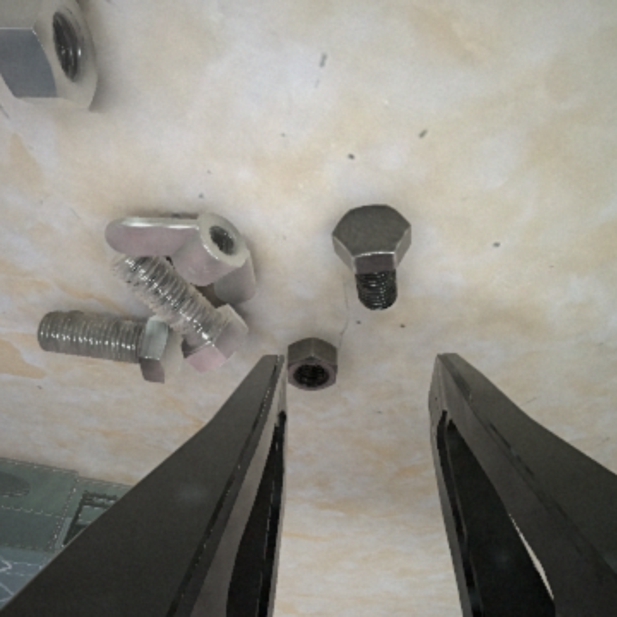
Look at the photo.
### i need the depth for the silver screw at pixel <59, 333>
The silver screw at pixel <59, 333> lies at roughly 17.1 centimetres from the camera.

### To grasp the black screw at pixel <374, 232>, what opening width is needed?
In reality, the black screw at pixel <374, 232> is 2.1 centimetres wide.

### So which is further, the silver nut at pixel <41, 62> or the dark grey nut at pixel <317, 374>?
For the silver nut at pixel <41, 62> versus the dark grey nut at pixel <317, 374>, the deeper object is the dark grey nut.

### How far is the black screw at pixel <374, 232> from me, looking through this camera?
The depth of the black screw at pixel <374, 232> is 14.1 centimetres.

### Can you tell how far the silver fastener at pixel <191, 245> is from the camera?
Seen from the camera, the silver fastener at pixel <191, 245> lies at a depth of 14.1 centimetres.

